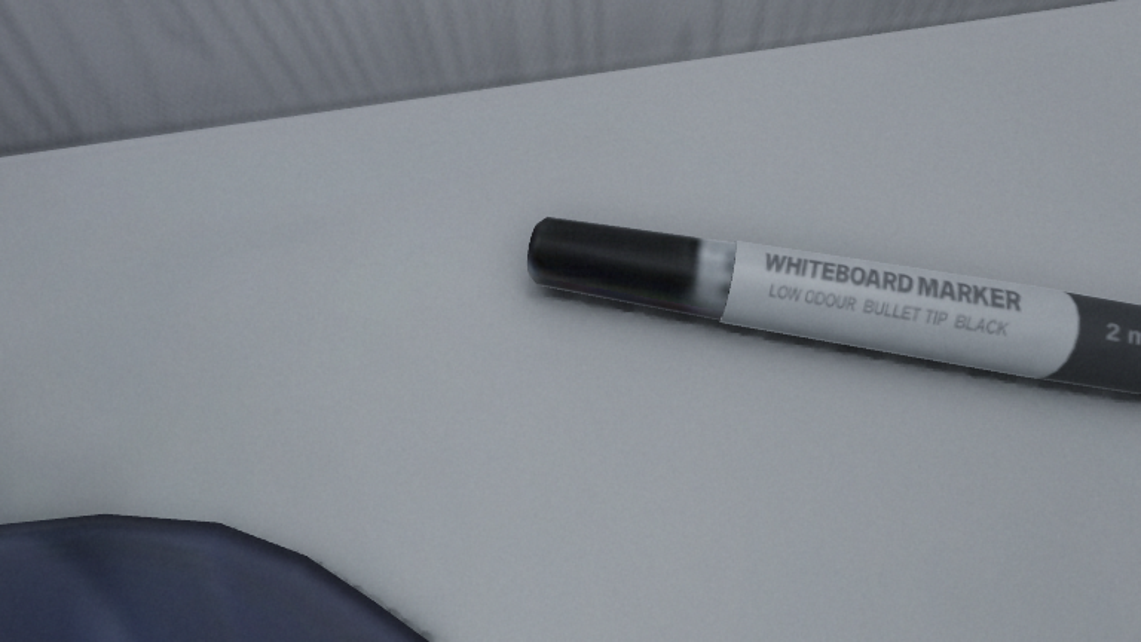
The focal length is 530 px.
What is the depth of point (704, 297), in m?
0.113
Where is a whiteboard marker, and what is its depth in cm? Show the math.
Location: (956, 320)
Opposite edges: (929, 359), (944, 272)
Size in the image = sqrt((944 - 929)^2 + (359 - 272)^2) = 88 px
True size ≈ 1.8 cm
Depth = focal length * true size / size in the image = 530 * 1.8 / 88 = 10.8 cm
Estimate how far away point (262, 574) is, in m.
0.092
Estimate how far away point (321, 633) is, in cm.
8.6
